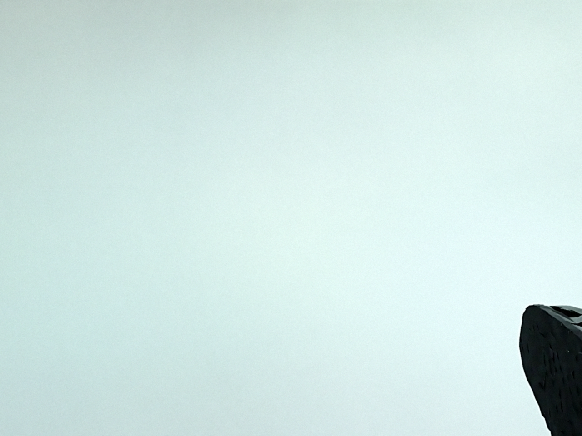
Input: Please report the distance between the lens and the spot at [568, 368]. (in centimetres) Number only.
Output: 9.0
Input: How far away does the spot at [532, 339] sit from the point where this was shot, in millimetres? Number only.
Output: 102
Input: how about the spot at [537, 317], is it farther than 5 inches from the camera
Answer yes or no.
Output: No.
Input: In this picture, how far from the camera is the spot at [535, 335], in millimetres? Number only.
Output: 101
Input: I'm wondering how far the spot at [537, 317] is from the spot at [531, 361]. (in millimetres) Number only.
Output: 8
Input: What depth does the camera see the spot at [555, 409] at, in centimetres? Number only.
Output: 9.5
